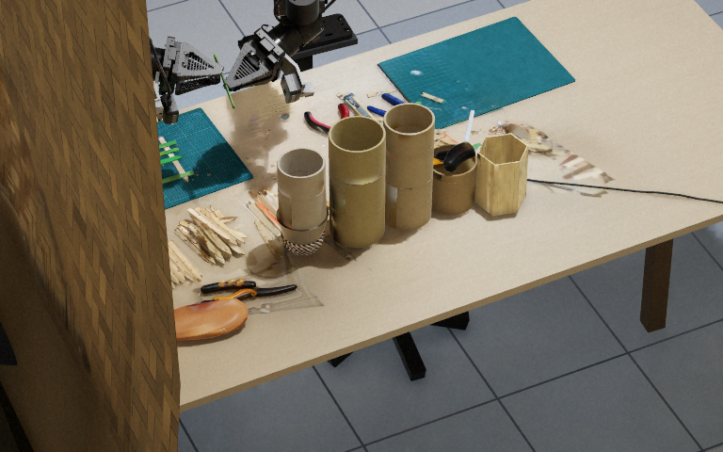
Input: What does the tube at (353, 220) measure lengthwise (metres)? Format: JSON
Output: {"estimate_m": 0.23}
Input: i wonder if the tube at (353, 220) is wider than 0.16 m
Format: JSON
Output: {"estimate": false}
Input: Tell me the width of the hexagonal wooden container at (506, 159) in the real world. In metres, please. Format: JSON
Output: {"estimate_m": 0.09}
